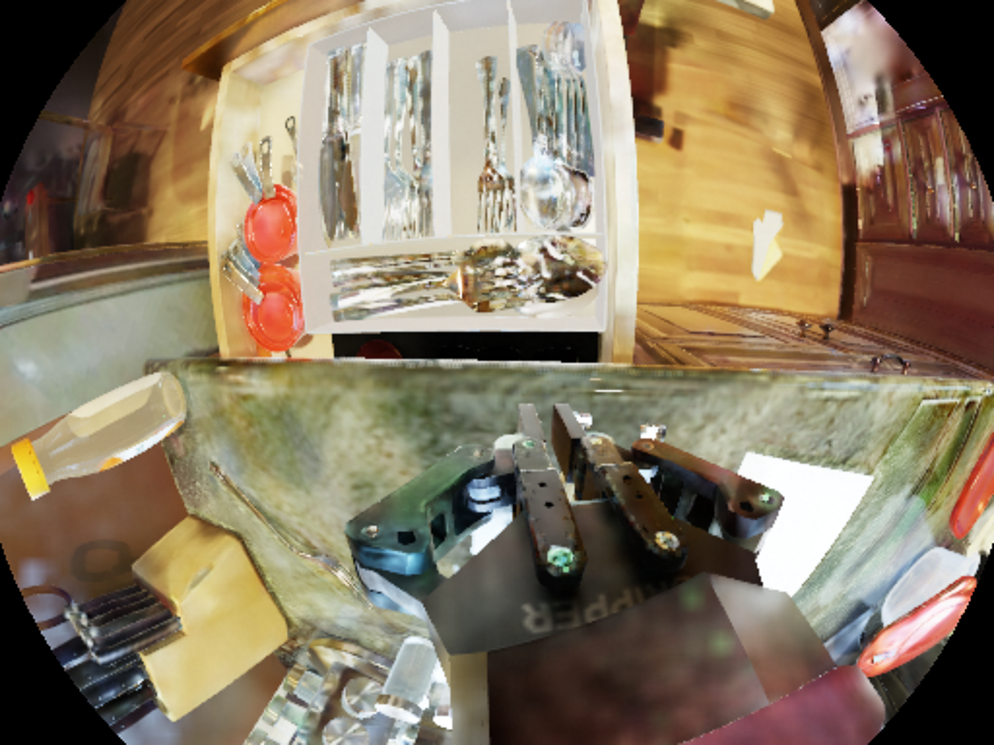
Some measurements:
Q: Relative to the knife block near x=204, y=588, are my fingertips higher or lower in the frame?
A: higher
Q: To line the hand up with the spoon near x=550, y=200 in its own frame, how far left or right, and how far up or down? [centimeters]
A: right by 2.8 cm and up by 12.6 cm
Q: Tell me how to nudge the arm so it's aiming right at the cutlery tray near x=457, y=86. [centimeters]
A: left by 5.3 cm and up by 25.9 cm
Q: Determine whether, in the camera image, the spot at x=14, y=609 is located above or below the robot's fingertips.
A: below
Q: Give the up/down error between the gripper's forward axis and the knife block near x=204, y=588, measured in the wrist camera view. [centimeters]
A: down by 19.6 cm
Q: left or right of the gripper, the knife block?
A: left
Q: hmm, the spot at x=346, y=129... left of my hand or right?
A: left
